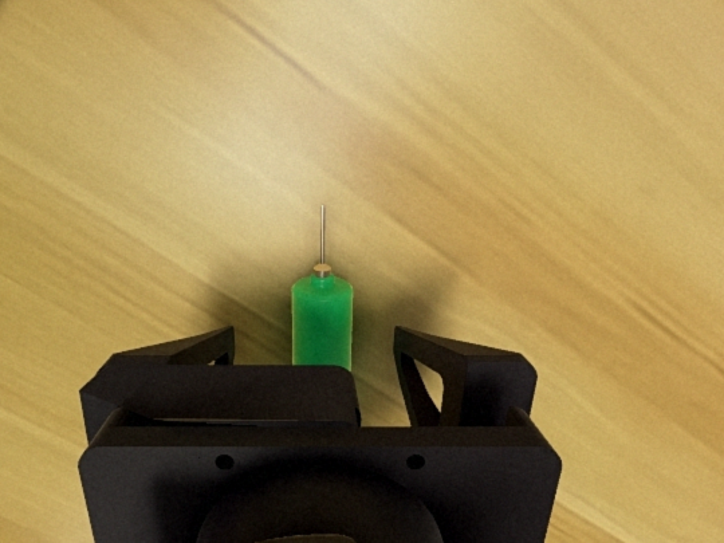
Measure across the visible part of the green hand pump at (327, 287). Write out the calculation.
Actual size ≈ 2.8 cm
Edge pixels: (292, 287), (352, 287)
Size in the image = 352 − 292 = 60 px
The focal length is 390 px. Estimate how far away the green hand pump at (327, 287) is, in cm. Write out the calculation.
Distance = focal length × actual size ÷ size in the image = 390 × 2.8 ÷ 60 = 18.2 cm
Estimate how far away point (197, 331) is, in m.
0.21
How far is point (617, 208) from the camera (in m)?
0.19
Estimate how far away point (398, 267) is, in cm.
20.0
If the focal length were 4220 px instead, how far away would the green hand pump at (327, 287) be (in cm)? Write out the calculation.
Distance = focal length × actual size ÷ size in the image = 4220 × 2.8 ÷ 60 = 196.9 cm
